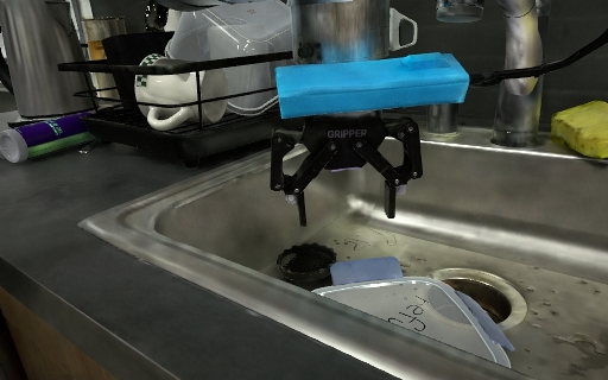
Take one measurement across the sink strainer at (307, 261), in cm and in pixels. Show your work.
True span ≈ 7.5 cm
Opposite edges: (277, 265), (335, 259)
Span in the image = √((335 − 277)² + (265 − 259)²) = 58 px
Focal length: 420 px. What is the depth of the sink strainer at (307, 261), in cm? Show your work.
Depth = focal length × true span ÷ span in the image = 420 × 7.5 ÷ 58 = 54.3 cm
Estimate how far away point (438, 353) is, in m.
0.200
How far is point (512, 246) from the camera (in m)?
0.530
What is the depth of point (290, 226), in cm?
57.2
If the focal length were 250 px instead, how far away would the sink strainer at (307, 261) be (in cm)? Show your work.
Depth = focal length × true span ÷ span in the image = 250 × 7.5 ÷ 58 = 32.3 cm
